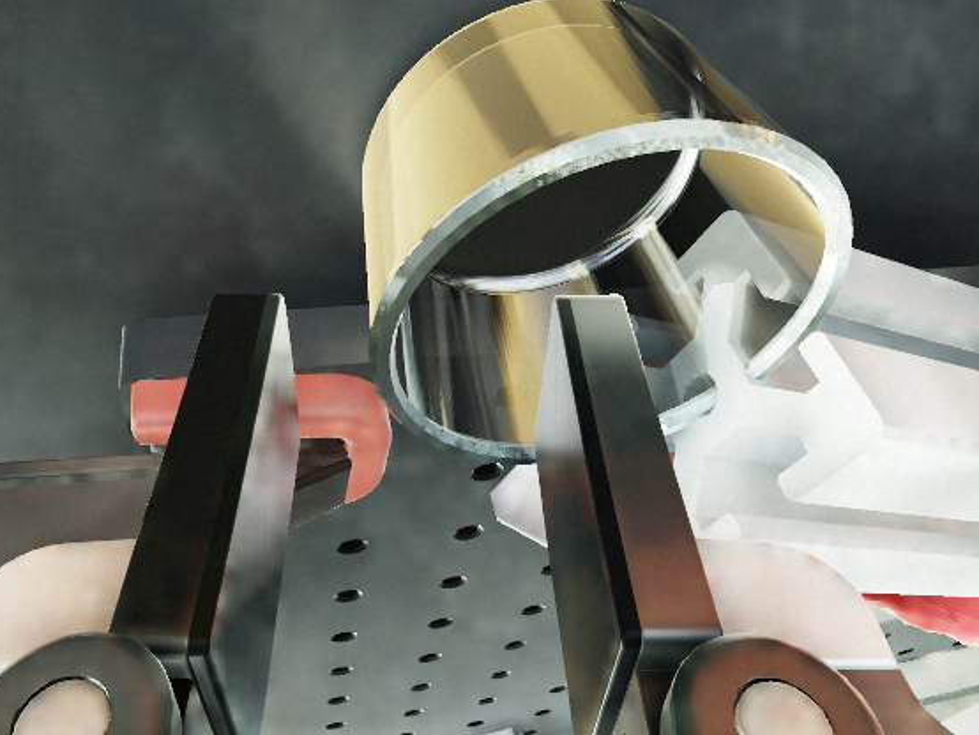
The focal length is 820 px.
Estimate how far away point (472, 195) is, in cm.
7.8
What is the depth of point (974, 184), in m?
0.14
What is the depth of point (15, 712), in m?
0.05
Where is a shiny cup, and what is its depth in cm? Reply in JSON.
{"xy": [538, 168], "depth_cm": 7.6}
